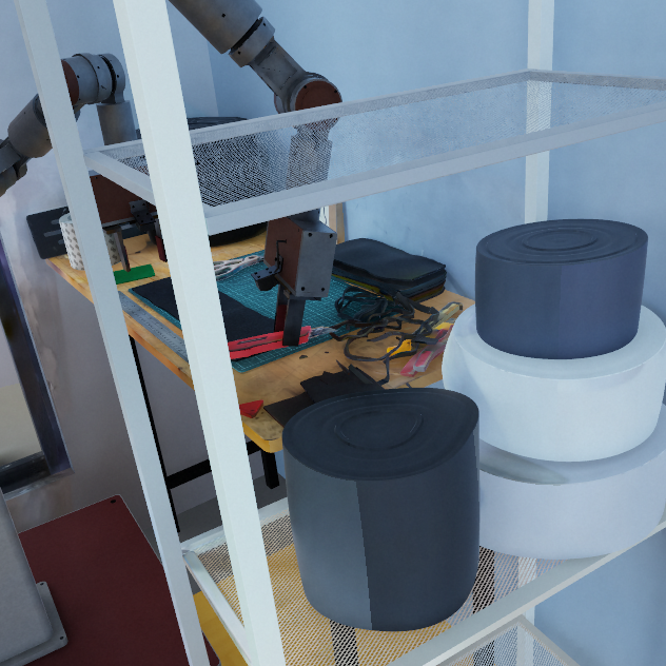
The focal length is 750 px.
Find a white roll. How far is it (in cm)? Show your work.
Position in the image: (615, 410)
Opposite edges: (443, 381), (664, 384)
Size in pixels = √((664 − 443)² + (384 − 381)²) = 221 px
True size ≈ 23.9 cm
Depth = focal length × true size / size in pixels = 750 × 23.9 / 221 = 81.1 cm
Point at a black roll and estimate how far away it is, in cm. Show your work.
Position in the image: (378, 557)
Opposite edges: (379, 390), (383, 631)
Size in pixels = √((383 − 379)² + (631 − 390)²) = 241 px
True size ≈ 25.2 cm
Depth = focal length × true size / size in pixels = 750 × 25.2 / 241 = 78.4 cm
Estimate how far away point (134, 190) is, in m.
0.56
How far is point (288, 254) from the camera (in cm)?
94.6
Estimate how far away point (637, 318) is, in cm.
81.2
